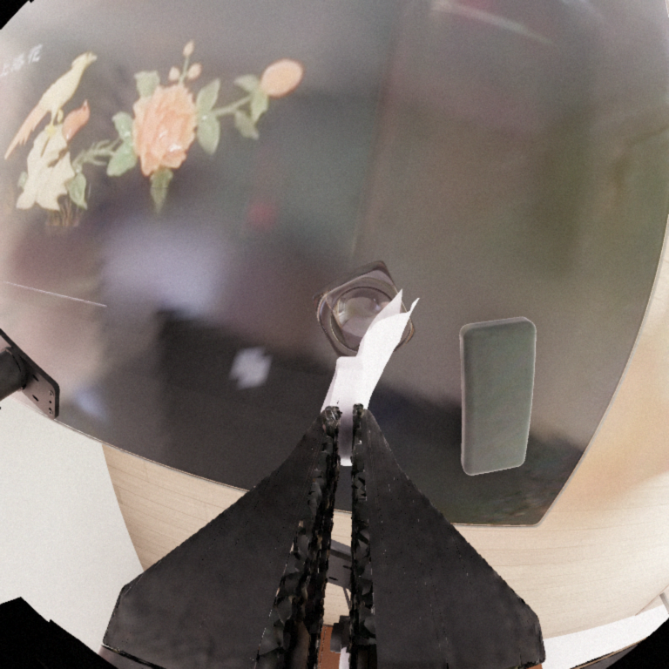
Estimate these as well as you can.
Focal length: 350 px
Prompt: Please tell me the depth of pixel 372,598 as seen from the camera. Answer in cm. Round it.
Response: about 3 centimetres

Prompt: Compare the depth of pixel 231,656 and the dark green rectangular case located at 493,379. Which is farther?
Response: the dark green rectangular case located at 493,379

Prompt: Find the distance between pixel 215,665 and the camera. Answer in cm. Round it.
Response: about 2 centimetres

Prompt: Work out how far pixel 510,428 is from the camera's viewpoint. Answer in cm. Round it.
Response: about 28 centimetres

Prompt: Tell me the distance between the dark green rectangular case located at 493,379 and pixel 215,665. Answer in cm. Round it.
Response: about 29 centimetres

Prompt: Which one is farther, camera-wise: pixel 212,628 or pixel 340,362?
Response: pixel 340,362

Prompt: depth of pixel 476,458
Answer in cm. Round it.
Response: about 30 centimetres

